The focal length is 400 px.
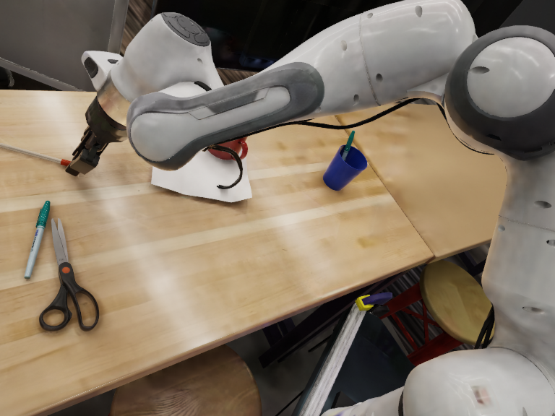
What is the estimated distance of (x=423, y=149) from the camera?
1.367 metres

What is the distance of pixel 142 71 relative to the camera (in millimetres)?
544

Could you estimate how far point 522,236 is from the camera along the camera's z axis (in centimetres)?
39.2

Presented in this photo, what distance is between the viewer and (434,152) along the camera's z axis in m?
1.391

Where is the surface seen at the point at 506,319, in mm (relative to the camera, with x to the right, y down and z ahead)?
(259, 126, 455)

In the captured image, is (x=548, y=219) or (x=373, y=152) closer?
(x=548, y=219)

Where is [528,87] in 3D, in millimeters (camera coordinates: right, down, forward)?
(205, -99, 328)

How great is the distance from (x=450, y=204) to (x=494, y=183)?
1.136ft

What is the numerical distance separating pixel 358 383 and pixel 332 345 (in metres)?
0.084

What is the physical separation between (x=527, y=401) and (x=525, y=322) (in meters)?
0.073

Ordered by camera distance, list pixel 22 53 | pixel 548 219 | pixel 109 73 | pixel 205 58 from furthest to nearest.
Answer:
1. pixel 22 53
2. pixel 109 73
3. pixel 205 58
4. pixel 548 219

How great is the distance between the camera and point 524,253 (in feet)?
1.276

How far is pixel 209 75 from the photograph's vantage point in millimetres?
554

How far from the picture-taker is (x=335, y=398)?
0.729 meters

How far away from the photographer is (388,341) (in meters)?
0.866

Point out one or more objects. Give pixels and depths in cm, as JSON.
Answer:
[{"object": "black scissors", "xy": [69, 281], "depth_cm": 59.8}, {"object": "marker", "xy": [37, 235], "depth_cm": 62.1}, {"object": "blue cup", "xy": [337, 181], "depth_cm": 99.5}]

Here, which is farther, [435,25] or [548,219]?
[435,25]

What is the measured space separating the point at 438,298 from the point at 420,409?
3.756ft
